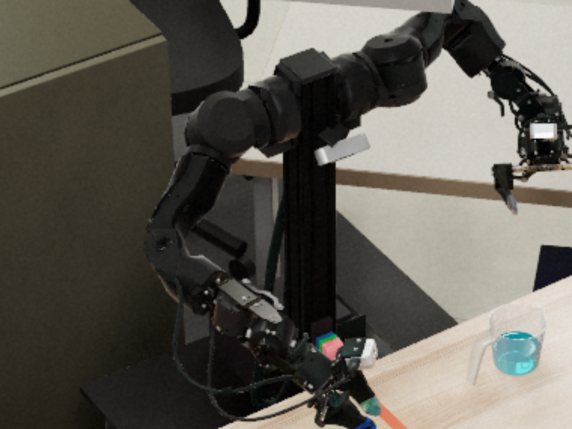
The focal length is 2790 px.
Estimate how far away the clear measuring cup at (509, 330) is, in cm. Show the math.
Real size ≈ 11.4 cm
Endpoints: (501, 372), (516, 302)
Size in the image = √((516 - 501)² + (372 - 302)²) = 72 px
Depth = focal length · real size / size in the image = 2790 · 11.4 / 72 = 441.8 cm
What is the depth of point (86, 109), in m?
4.662
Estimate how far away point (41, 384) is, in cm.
492.9
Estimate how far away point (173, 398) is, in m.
4.741
